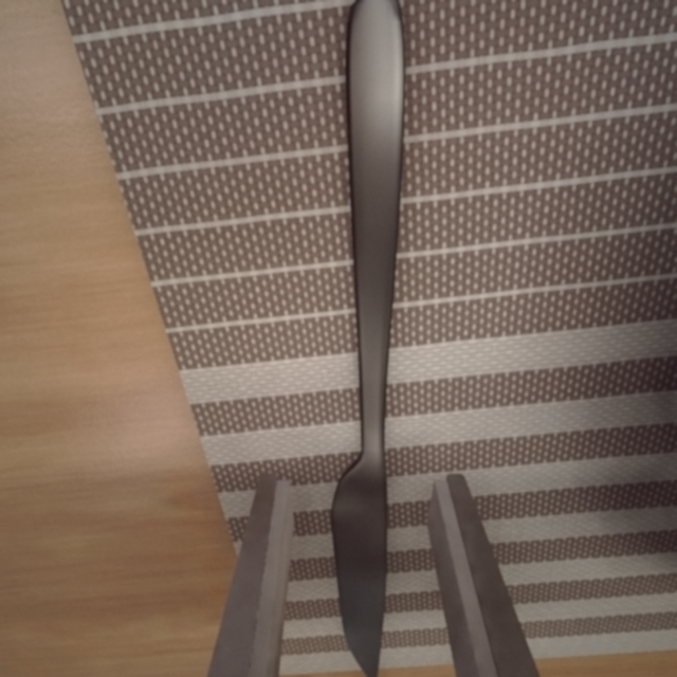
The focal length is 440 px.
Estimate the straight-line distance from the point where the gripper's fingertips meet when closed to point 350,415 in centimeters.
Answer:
2.4

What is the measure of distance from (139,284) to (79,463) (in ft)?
0.216

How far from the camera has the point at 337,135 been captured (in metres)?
0.093

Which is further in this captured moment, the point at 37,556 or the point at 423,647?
the point at 423,647

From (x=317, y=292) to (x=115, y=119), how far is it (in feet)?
0.186

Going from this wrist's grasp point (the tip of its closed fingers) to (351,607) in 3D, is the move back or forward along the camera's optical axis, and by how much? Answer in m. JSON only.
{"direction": "forward", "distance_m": 0.051}

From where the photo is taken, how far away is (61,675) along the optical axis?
0.187m

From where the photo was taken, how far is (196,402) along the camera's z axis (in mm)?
123

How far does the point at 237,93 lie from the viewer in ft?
0.294

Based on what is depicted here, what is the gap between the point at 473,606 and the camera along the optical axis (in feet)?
0.265

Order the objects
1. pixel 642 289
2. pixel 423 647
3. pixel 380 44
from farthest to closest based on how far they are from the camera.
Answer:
pixel 423 647
pixel 642 289
pixel 380 44

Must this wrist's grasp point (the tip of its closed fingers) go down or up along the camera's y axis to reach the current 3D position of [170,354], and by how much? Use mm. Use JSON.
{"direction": "up", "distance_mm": 37}

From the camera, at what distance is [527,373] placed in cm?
11.9

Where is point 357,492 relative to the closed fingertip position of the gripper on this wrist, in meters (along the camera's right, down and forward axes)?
(0.000, 0.006, 0.025)

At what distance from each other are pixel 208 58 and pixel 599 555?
187mm

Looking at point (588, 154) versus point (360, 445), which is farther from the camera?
point (360, 445)

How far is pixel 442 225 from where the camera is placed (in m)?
0.101

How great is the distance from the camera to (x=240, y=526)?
145mm

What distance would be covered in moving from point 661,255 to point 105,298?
0.138m

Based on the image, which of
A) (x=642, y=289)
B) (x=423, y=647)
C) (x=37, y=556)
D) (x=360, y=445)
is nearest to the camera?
(x=642, y=289)

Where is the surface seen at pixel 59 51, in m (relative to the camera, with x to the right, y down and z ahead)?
(-0.056, -0.058, 0.088)

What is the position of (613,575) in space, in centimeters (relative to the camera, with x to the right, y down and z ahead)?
(9.8, 8.5, 15.6)

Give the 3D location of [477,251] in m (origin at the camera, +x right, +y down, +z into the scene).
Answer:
(0.033, -0.021, 0.104)

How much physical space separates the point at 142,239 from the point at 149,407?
0.165 ft

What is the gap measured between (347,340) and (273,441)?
0.040 m

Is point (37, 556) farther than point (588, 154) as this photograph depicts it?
Yes

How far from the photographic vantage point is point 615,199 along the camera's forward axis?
0.325ft
